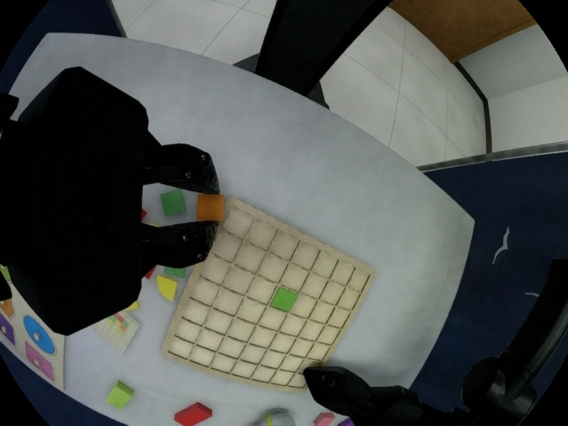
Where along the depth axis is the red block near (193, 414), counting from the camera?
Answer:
Roughly 7.9 inches from the viewpoint.
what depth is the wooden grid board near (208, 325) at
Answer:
Estimated at 8.7 inches.
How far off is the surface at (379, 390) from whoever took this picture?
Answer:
That's 7.8 inches.
